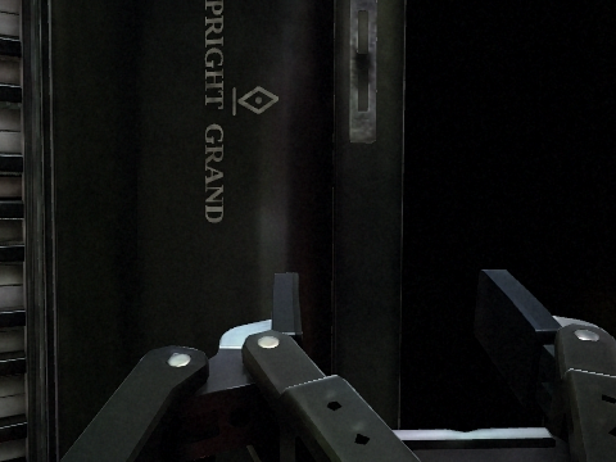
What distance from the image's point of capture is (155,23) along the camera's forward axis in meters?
0.265

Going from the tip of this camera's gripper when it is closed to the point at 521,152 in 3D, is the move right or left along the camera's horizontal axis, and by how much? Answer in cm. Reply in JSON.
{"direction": "right", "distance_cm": 6.0}

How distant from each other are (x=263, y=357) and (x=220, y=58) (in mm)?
184

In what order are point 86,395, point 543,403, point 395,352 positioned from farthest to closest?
point 86,395
point 395,352
point 543,403

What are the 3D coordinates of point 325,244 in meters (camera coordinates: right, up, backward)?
(0.007, -0.006, -0.238)

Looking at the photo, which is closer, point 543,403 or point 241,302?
point 543,403

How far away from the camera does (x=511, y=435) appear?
0.307 ft

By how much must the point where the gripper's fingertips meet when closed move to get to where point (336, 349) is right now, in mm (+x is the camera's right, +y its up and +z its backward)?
(-13, -23, -33)

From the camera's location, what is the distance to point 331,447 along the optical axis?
3.23 inches

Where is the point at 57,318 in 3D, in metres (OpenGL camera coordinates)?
(-0.113, -0.040, -0.248)

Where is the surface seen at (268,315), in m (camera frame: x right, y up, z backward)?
(-0.018, -0.039, -0.260)

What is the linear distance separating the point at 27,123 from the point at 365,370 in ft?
0.823

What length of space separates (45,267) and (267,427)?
8.31 inches

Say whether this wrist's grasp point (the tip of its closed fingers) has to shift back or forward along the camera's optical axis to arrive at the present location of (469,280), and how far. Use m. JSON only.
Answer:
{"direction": "forward", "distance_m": 0.075}

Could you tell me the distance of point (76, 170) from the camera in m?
0.249

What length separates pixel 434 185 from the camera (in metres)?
0.261

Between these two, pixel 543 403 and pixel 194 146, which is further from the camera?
pixel 194 146

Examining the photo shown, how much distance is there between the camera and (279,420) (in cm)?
10.1

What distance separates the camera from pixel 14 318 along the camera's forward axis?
335 millimetres

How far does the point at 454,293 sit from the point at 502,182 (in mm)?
54

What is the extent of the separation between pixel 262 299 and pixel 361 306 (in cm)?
7.2

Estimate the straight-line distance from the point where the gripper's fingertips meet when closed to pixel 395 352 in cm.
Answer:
3.9

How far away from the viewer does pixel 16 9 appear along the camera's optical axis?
0.336 meters

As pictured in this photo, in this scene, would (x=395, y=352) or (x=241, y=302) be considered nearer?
(x=395, y=352)

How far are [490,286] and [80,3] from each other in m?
0.213

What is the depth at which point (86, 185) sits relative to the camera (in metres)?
0.253

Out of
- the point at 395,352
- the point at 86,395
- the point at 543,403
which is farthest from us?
the point at 86,395
